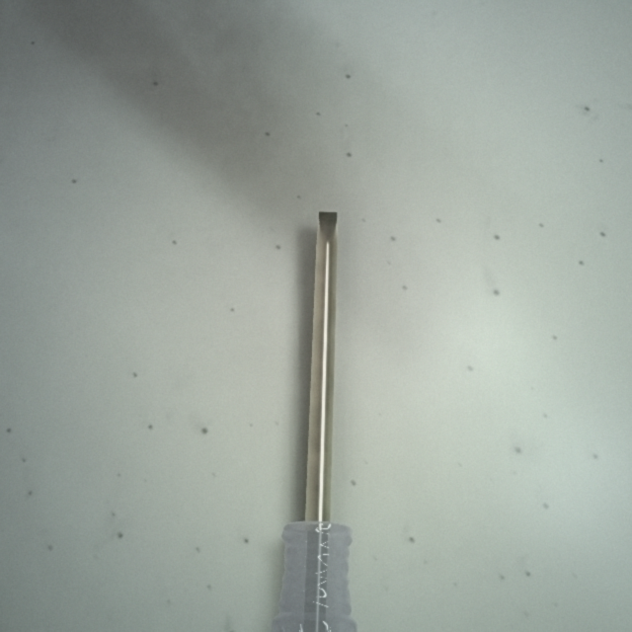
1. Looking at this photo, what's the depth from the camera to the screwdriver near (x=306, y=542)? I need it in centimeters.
13.3
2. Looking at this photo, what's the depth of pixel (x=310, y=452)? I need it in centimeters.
14.4
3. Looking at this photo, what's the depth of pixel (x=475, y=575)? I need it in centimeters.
14.3
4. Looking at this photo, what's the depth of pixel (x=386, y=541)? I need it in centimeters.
14.6
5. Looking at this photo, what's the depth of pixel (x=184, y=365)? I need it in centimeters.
16.2
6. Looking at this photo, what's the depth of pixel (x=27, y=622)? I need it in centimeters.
13.9
